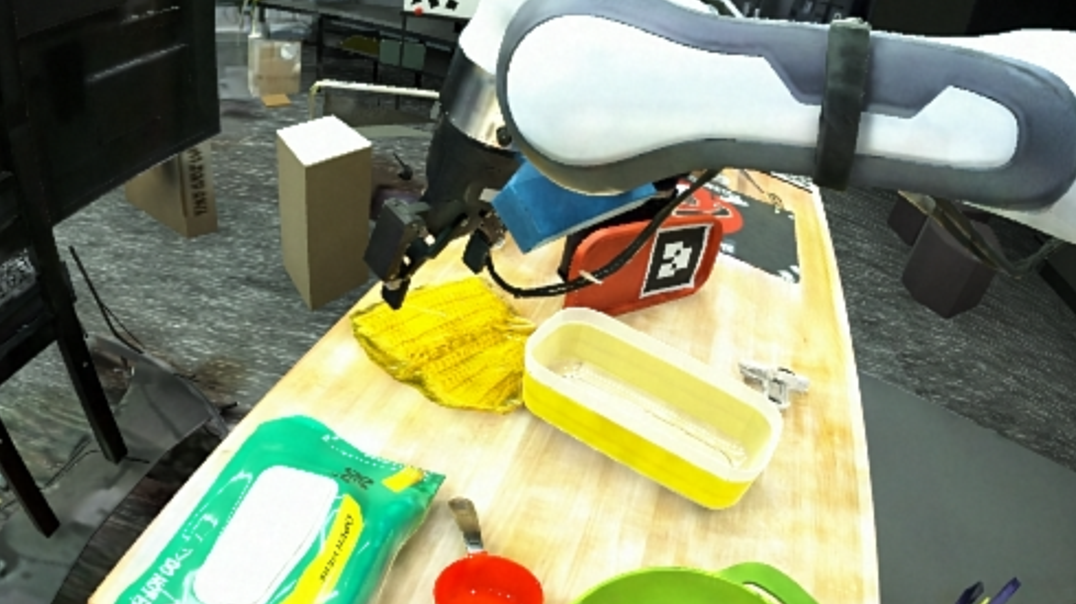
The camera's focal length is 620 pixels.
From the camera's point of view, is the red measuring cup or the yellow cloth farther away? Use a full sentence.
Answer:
Ranking the yellow cloth and the red measuring cup by depth, the farther comes out as the yellow cloth.
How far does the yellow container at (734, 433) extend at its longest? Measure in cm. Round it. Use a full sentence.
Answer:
Tip to tip, the yellow container at (734, 433) measures about 25 cm.
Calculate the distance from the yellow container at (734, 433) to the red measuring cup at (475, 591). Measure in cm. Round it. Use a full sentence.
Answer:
Between the yellow container at (734, 433) and the red measuring cup at (475, 591), the distance is 30 cm.
